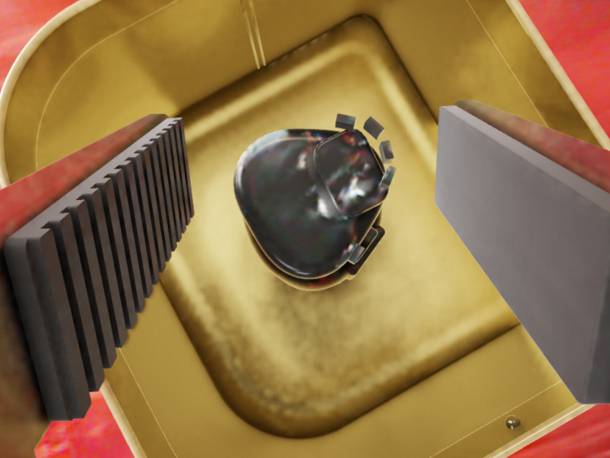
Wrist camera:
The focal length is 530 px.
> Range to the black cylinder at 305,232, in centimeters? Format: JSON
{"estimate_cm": 13.5}
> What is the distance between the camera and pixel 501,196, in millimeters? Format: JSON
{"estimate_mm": 72}
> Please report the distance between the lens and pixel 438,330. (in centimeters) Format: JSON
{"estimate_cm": 20.7}
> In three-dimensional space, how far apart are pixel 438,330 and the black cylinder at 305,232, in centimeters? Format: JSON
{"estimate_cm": 9.7}
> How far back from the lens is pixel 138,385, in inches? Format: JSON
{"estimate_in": 5.4}
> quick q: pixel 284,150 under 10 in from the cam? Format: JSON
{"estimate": true}
